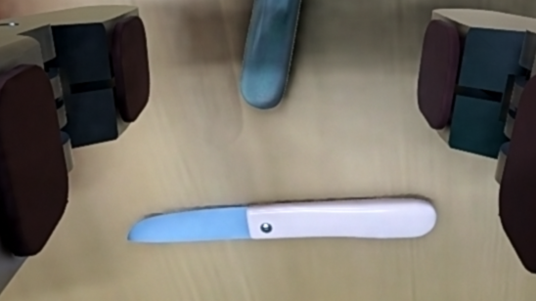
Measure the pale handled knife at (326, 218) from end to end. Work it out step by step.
Real size ≈ 16.4 cm
Opposite edges: (136, 222), (436, 217)
Apparent size = √((436 - 136)² + (222 - 217)²) = 300 px
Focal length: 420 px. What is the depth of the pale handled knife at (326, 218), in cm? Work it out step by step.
Depth = focal length × real size / apparent size = 420 × 16.4 / 300 = 23.0 cm
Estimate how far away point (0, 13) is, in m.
0.21
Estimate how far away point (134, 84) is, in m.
0.13
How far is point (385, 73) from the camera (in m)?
0.20
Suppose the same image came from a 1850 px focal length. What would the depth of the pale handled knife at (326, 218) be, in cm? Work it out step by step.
Depth = focal length × real size / apparent size = 1850 × 16.4 / 300 = 101.1 cm
